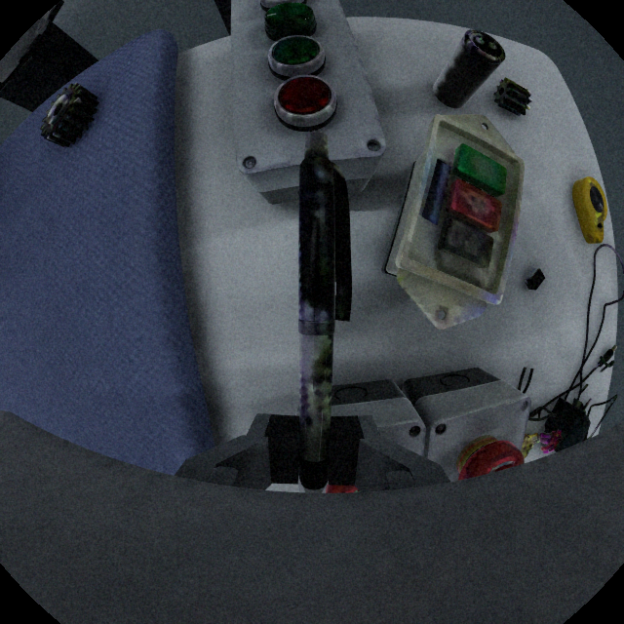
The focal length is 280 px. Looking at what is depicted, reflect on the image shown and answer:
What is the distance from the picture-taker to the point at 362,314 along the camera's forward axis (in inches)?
7.28

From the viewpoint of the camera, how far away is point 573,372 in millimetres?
184

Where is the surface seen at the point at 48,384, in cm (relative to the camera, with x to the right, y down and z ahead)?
(-23.3, 6.4, 15.8)

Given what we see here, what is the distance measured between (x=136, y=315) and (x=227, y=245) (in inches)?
3.08

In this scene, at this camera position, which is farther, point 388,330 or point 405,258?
point 388,330

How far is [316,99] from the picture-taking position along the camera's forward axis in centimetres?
9.7

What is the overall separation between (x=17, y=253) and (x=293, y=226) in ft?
0.86

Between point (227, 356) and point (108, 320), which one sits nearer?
point (108, 320)

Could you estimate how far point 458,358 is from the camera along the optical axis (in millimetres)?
186

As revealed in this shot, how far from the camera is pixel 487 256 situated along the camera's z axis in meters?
0.10

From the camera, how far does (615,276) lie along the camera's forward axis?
168 mm

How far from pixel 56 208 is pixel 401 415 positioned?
281 millimetres

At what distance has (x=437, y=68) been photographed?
15.4 centimetres

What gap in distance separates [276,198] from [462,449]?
0.614 feet

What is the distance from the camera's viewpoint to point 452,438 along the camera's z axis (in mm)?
126

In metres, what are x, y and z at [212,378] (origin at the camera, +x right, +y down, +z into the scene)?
(-0.076, 0.051, 0.195)

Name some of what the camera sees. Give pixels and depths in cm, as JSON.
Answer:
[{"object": "black capacitor", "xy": [461, 69], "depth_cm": 11.4}, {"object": "small yellow tape measure", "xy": [592, 227], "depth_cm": 14.9}, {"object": "cream switch box", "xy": [474, 179], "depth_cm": 10.2}, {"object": "small black gear", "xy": [517, 100], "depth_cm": 13.4}, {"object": "black power adapter", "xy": [559, 431], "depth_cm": 16.4}]

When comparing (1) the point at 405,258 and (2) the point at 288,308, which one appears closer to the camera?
(1) the point at 405,258
